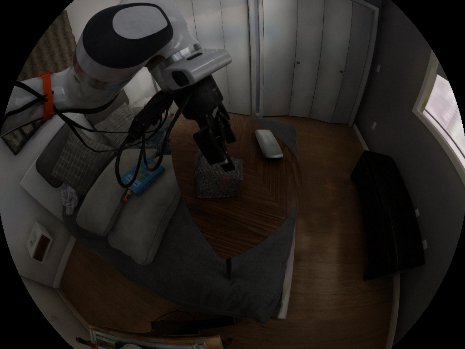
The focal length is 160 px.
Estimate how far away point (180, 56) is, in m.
0.165
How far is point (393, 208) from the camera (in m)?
0.814
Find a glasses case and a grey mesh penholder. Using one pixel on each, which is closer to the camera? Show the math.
Glasses case: pixel (269, 147), depth ≈ 48.9 cm
Grey mesh penholder: pixel (196, 188), depth ≈ 36.4 cm
Depths: 36.4 < 48.9
Closer to the camera: grey mesh penholder
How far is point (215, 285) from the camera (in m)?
0.650
